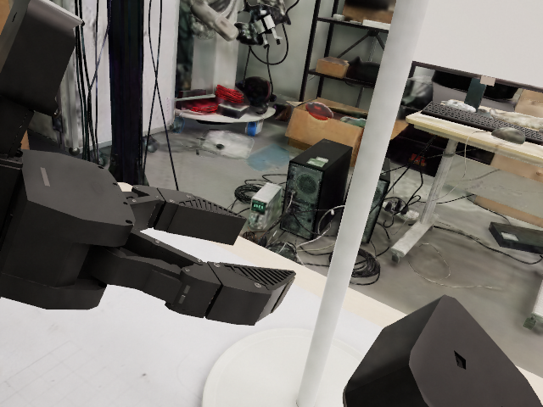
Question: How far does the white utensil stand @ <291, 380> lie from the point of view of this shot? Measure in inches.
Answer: 18.1 inches

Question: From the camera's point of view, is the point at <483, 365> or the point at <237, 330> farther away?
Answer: the point at <237, 330>

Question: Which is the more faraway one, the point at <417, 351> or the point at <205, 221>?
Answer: the point at <205, 221>

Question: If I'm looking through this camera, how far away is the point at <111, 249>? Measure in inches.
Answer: 9.0 inches

